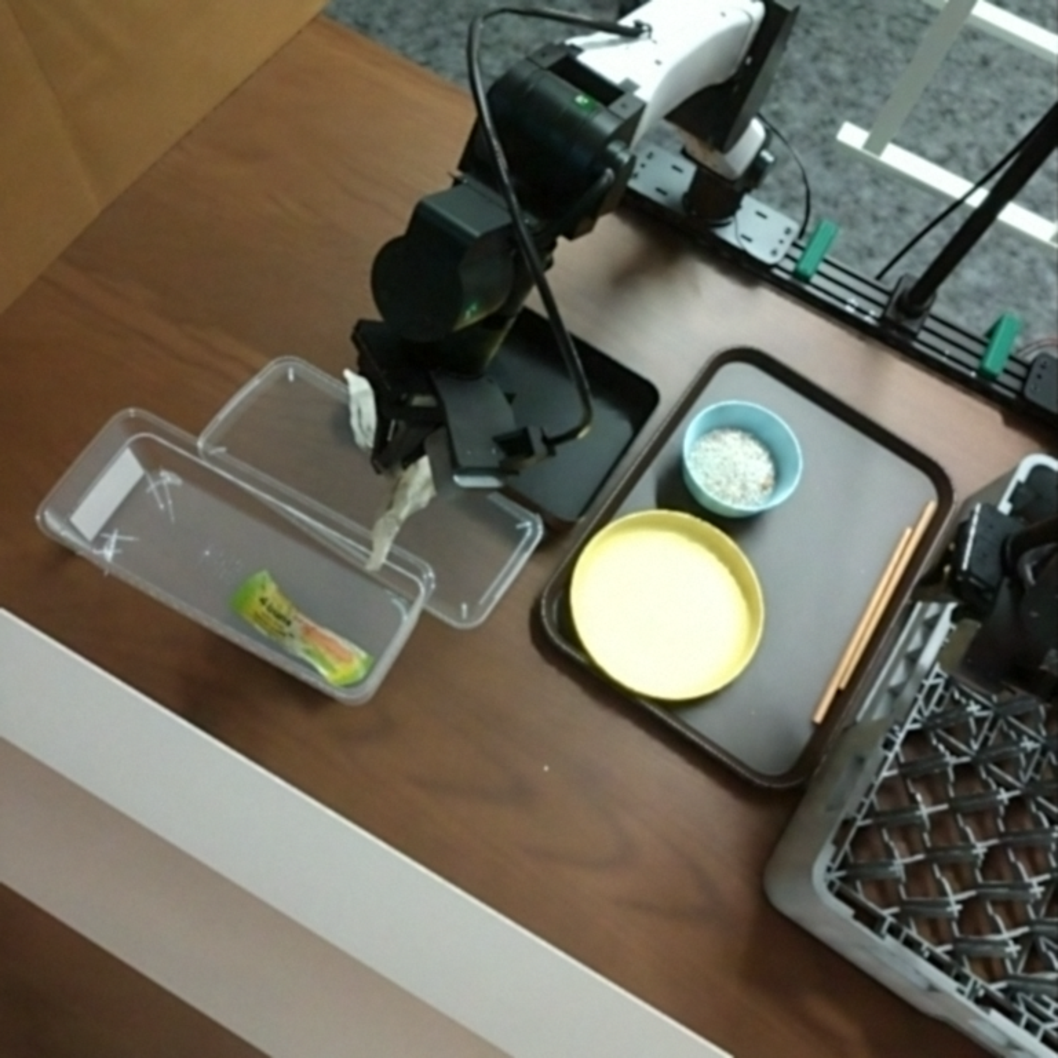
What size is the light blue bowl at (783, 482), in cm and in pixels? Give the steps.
Actual span ≈ 12.2 cm
Opposite edges: (683, 459), (801, 459)
Span in the image = 801 - 683 = 118 px
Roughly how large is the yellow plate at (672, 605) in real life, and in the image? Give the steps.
Actual span ≈ 18.8 cm
Opposite edges: (596, 534), (736, 674)
Span in the image = sqrt((736 - 596)^2 + (674 - 534)^2) = 198 px
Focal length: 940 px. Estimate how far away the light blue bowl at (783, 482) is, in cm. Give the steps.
Depth = focal length * actual span / span in the image = 940 * 12.2 / 118 = 97.2 cm
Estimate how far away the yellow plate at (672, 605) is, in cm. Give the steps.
Depth = focal length * actual span / span in the image = 940 * 18.8 / 198 = 89.3 cm
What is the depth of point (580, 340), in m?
0.966
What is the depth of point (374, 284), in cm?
49.5
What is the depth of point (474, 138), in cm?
52.4
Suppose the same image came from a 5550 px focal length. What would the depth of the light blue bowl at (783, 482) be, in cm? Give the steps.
Depth = focal length * actual span / span in the image = 5550 * 12.2 / 118 = 573.8 cm
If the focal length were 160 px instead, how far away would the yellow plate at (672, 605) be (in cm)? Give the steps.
Depth = focal length * actual span / span in the image = 160 * 18.8 / 198 = 15.2 cm
